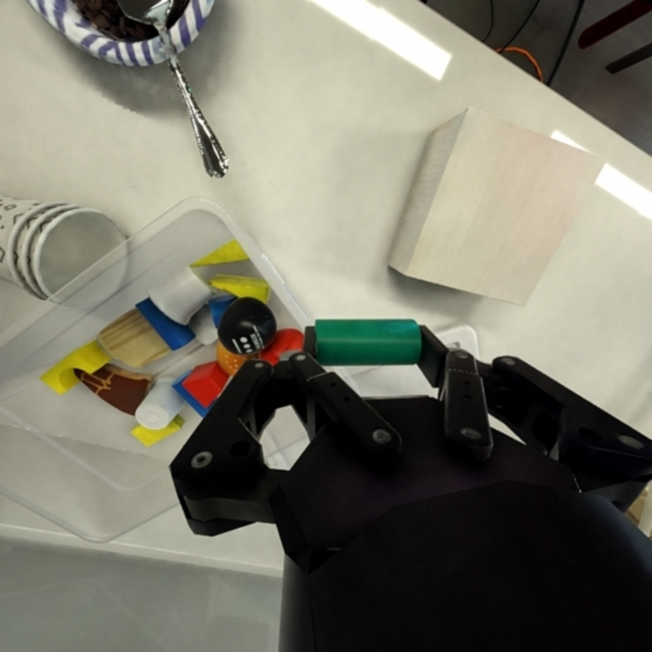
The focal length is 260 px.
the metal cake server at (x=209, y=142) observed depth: 194 millimetres
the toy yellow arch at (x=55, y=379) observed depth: 293 millimetres
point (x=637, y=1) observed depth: 309 millimetres
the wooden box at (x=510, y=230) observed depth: 234 millimetres
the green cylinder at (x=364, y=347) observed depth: 149 millimetres
